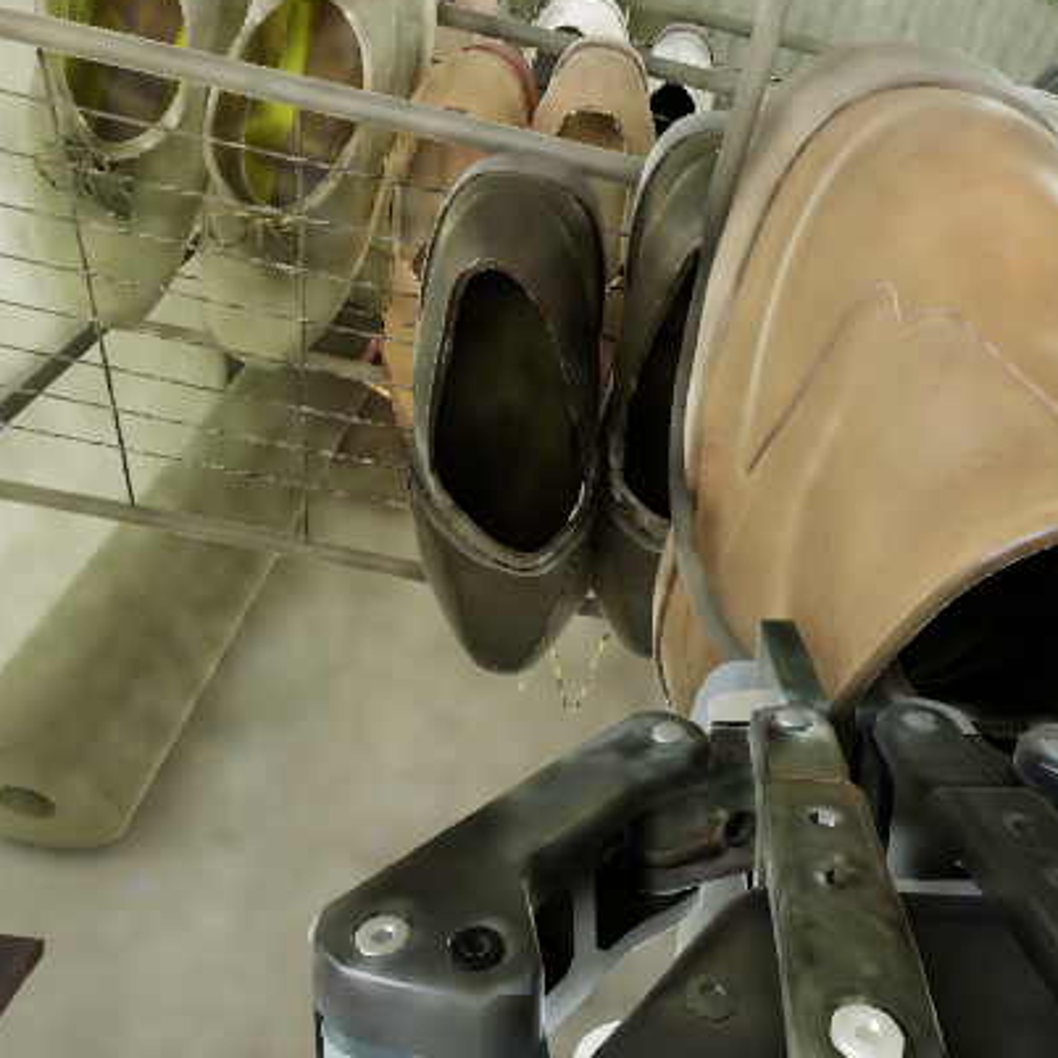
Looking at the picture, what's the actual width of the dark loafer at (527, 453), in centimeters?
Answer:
approx. 8 centimeters
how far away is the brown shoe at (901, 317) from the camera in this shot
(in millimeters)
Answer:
approx. 152 millimeters
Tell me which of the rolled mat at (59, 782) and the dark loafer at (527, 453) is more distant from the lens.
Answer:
the rolled mat
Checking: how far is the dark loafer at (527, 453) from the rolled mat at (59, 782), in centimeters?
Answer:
approx. 39 centimeters
